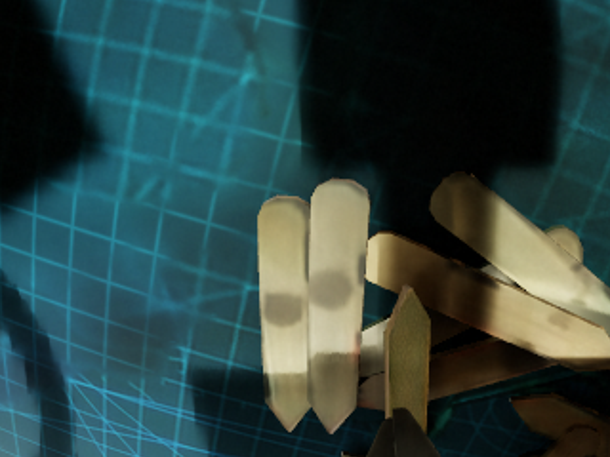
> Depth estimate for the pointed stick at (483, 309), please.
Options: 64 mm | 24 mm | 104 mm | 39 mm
104 mm
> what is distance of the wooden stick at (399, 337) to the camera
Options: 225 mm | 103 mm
103 mm
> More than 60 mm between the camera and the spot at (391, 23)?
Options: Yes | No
Yes
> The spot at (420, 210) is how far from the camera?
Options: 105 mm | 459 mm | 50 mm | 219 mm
105 mm
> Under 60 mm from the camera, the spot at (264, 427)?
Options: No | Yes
No
